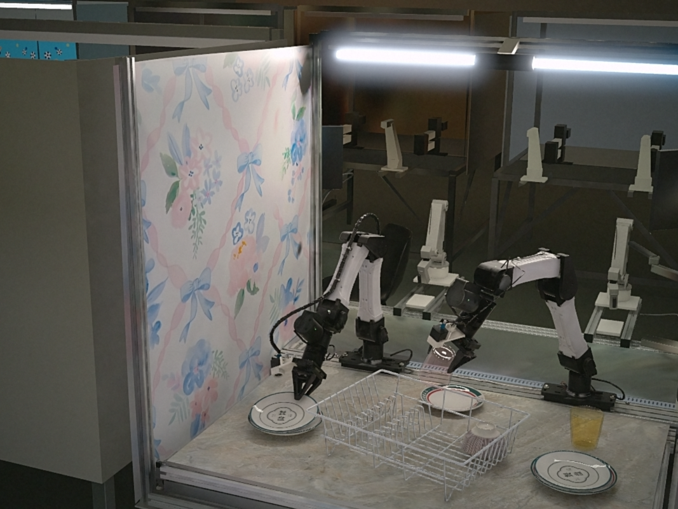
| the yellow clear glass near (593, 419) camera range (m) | 2.39 |
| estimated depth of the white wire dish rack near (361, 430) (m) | 2.19 |
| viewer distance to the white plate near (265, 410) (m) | 2.49 |
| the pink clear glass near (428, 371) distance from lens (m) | 2.34 |
